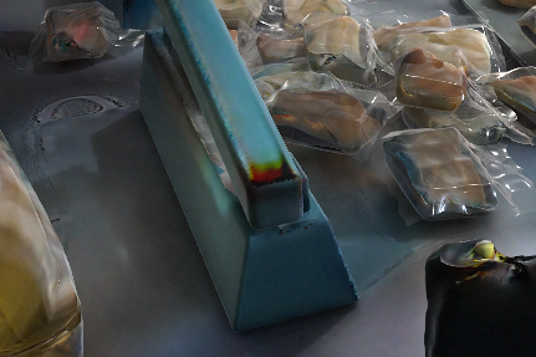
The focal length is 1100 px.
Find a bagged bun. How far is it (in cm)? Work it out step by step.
Location: (330, 111)
Edge pixels: (266, 99), (382, 127)
Span in pixels = √((382 - 266)² + (127 - 99)²) = 119 px
Physical span ≈ 11.2 cm
Depth = focal length · physical span / span in pixels = 1100 · 11.2 / 119 = 103.5 cm
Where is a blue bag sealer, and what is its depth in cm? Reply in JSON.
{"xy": [285, 266], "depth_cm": 80.9}
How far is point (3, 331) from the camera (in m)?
0.685
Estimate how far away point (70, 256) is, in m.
0.927
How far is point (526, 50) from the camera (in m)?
1.221
